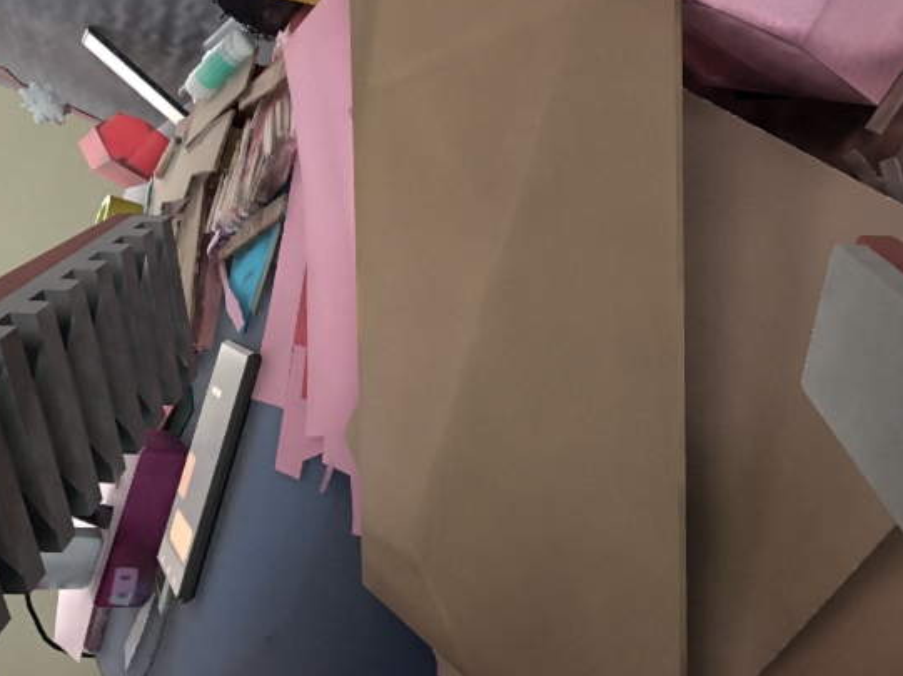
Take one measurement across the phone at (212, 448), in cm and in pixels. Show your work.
Actual span: about 16.1 cm
Endpoints: (172, 589), (243, 345)
Apparent span = sqrt((243 - 172)^2 + (589 - 345)^2) = 254 px
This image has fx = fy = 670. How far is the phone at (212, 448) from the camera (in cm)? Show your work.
Distance from the camera = focal length * actual span / apparent span = 670 * 16.1 / 254 = 42.5 cm
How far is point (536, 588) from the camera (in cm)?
18.4
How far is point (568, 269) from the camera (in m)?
0.175
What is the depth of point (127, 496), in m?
0.484
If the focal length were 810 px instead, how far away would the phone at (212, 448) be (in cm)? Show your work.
Distance from the camera = focal length * actual span / apparent span = 810 * 16.1 / 254 = 51.3 cm
